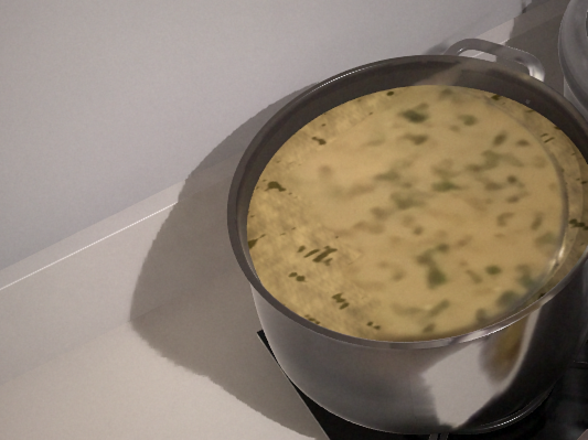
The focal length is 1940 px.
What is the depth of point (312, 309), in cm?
122.4
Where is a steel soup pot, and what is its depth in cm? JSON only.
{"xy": [444, 211], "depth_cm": 126.0}
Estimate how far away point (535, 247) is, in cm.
123.0
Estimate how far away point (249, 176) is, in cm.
129.3
